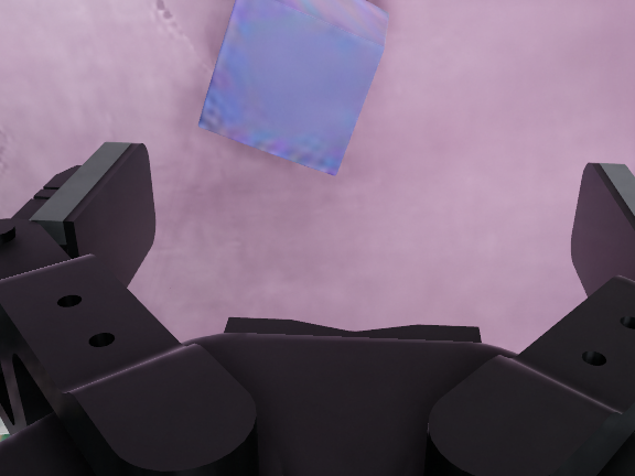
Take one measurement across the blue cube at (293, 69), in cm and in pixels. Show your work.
Physical size ≈ 6.7 cm
Edges: (221, 44), (366, 94)
Size in the image = √((366 - 221)² + (94 - 44)²) = 153 px
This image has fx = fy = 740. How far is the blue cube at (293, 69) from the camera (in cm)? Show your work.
Distance = focal length · physical size / size in the image = 740 · 6.7 / 153 = 32.4 cm
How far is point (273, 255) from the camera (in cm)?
46.0
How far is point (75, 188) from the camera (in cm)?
12.1
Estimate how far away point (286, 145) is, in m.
0.34
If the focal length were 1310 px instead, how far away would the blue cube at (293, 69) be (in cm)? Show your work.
Distance = focal length · physical size / size in the image = 1310 · 6.7 / 153 = 57.4 cm
